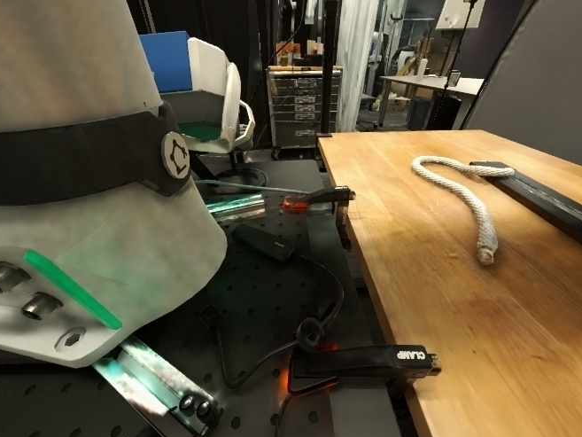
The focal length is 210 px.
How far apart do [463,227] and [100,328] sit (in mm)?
438

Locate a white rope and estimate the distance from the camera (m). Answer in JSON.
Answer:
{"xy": [489, 247], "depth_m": 0.260}

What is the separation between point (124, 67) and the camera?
4.59 inches

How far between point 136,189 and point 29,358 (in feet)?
0.47

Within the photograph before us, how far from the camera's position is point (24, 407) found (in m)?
0.16

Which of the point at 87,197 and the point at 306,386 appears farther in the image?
the point at 306,386

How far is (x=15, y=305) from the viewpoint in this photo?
17.3 cm

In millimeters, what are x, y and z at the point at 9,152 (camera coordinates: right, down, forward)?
(-124, -30, 99)

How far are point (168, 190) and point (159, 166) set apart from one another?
0.057 ft

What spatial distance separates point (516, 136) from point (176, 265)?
1218 millimetres

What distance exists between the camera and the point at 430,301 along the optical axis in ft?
0.73

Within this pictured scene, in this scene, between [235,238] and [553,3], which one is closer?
[235,238]

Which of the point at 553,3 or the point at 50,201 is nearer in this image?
the point at 50,201

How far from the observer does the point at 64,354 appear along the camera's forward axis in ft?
0.49

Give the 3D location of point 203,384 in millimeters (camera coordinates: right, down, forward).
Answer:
(-63, 121, 162)

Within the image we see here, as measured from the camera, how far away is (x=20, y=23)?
0.09 meters

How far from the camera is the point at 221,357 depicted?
171mm

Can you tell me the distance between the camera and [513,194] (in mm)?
371

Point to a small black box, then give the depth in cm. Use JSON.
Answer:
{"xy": [266, 243], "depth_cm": 25.8}
